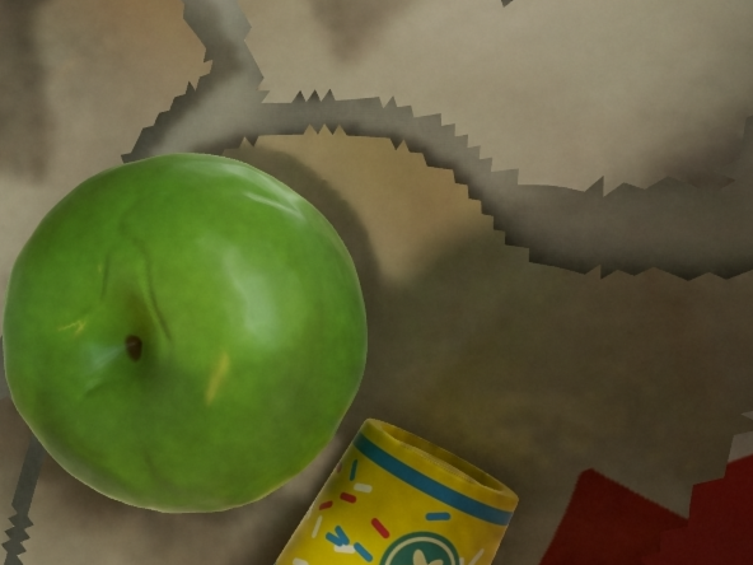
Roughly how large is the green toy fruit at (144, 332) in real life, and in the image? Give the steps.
Physical size ≈ 7.3 cm
Opposite edges: (2, 332), (367, 332)
Apparent size = 367 - 2 = 365 px
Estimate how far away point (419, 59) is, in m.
0.16
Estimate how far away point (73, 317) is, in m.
0.15
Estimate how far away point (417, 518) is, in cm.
15.7
